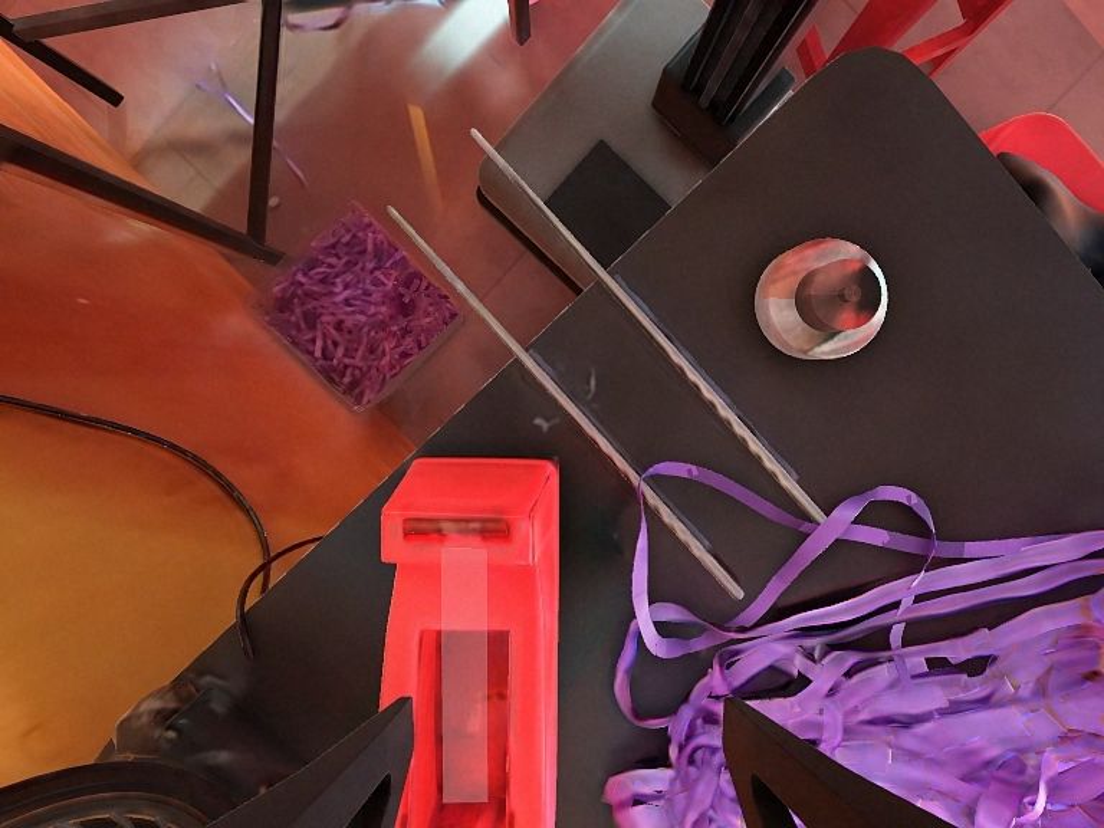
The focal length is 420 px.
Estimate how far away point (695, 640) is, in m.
0.195
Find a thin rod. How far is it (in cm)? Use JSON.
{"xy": [587, 419], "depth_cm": 18.3}
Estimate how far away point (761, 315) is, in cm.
17.8
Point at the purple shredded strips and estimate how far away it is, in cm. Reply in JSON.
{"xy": [358, 352], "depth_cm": 78.1}
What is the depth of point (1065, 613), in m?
0.185
